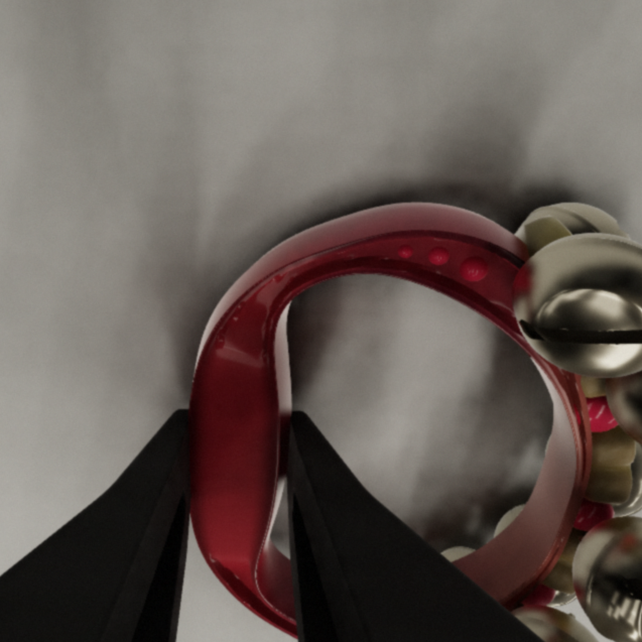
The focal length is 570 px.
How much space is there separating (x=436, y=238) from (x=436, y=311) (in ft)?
0.106

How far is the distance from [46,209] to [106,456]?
0.190ft

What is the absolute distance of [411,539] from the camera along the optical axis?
72 millimetres

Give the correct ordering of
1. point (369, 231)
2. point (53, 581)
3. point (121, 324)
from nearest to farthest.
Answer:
point (53, 581)
point (369, 231)
point (121, 324)

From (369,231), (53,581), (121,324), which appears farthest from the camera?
(121,324)

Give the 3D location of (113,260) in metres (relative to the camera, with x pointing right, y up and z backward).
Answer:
(-0.039, 0.011, -0.103)

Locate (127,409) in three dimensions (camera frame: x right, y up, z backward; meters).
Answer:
(-0.041, -0.018, -0.121)

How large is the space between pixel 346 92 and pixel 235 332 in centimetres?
4.4

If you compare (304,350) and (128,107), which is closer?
(128,107)

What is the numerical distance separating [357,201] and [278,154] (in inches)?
0.65

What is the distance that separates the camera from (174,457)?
9.0 cm

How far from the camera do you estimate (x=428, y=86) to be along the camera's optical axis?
0.302 ft

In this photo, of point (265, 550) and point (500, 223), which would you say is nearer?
point (500, 223)

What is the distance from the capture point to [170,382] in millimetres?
118

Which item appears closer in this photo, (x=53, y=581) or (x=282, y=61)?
(x=53, y=581)

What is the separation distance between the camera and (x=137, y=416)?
122 millimetres

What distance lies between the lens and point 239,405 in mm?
103

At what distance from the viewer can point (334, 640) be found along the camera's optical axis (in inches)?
3.76

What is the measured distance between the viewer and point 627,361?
2.94 inches

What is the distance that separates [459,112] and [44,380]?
0.095 metres

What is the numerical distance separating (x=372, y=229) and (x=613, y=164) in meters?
0.048

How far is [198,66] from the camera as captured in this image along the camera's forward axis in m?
0.087

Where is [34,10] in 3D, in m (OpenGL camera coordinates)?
(-0.044, 0.048, -0.080)
